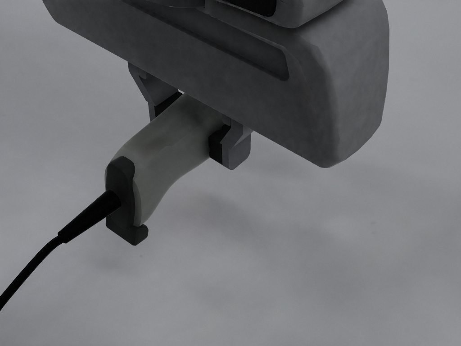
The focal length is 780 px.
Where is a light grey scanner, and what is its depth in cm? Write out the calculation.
Location: (132, 198)
Edge pixels: (114, 155), (164, 195)
Size in the image = sqrt((164 - 114)^2 + (195 - 155)^2) = 64 px
Actual size: about 3.3 cm
Distance from the camera = focal length * actual size / size in the image = 780 * 3.3 / 64 = 40.2 cm
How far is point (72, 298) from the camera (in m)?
0.46
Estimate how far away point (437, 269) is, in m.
0.49
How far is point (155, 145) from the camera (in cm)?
39.2
